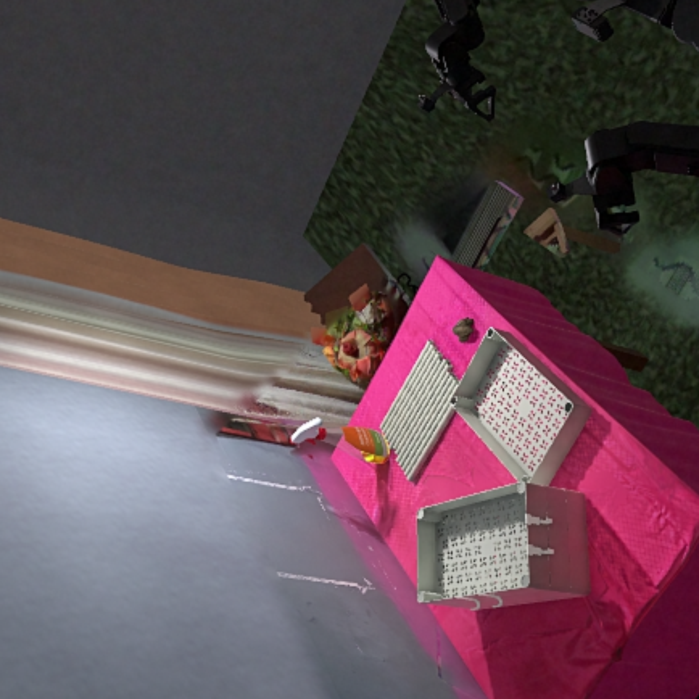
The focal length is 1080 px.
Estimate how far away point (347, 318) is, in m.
3.325
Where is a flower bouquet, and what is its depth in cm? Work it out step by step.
Location: (363, 359)
Edge pixels: (330, 360), (392, 309)
Size in the image = √((392 − 330)² + (360 − 309)²) = 80 px
True size ≈ 24.8 cm
Distance from the camera = focal length × true size / size in the image = 1080 × 24.8 / 80 = 334.8 cm
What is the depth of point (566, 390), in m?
2.269
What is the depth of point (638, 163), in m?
1.763
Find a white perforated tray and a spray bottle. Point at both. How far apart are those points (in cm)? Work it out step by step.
White perforated tray: pixel (464, 405), depth ≈ 256.5 cm
Spray bottle: pixel (369, 448), depth ≈ 281.8 cm
Offset in the image plane ≈ 22.2 cm
Depth offset = 281.8 − 256.5 = 25.3 cm
Straight-line distance = √(offset in the image plane² + depth offset²) = √(22.2² + 25.3²) = 33.7 cm
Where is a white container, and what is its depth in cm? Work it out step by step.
Location: (426, 541)
Edge pixels: (481, 493), (486, 598)
Size in the image = √((486 − 481)² + (598 − 493)²) = 105 px
True size ≈ 22.7 cm
Distance from the camera = focal length × true size / size in the image = 1080 × 22.7 / 105 = 233.5 cm
